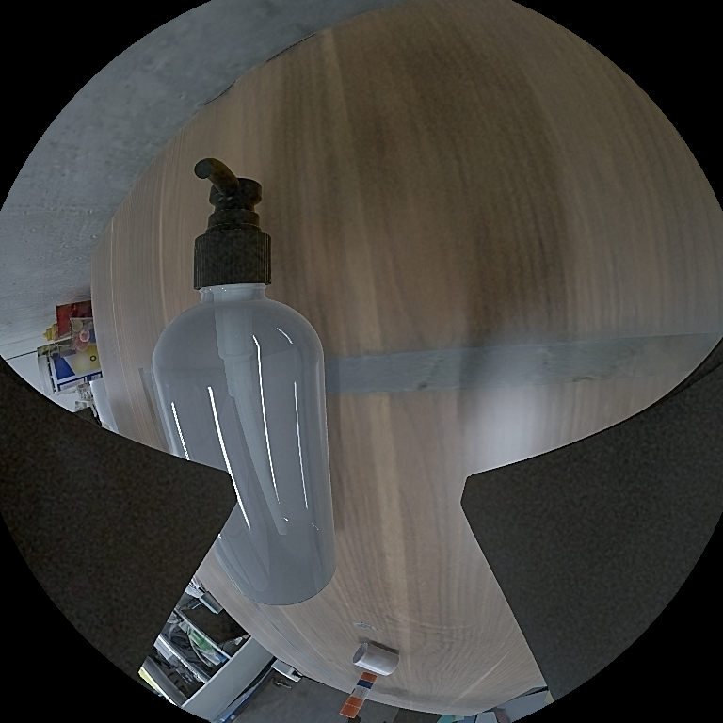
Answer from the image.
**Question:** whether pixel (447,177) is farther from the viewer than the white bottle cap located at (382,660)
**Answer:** No.

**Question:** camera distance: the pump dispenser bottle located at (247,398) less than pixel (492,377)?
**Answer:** Yes.

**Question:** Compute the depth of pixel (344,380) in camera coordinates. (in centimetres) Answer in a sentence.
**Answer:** Pixel (344,380) is at a depth of 12.2 cm.

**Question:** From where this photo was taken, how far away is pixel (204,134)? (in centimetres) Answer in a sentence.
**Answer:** Pixel (204,134) lies at roughly 12.6 cm from the camera.

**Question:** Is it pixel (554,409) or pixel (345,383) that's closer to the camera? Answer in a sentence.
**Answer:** From the camera's viewpoint, the closer of pixel (554,409) and pixel (345,383) is pixel (554,409).

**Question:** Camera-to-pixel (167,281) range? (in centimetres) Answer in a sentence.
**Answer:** Pixel (167,281) lies at roughly 16.8 cm from the camera.

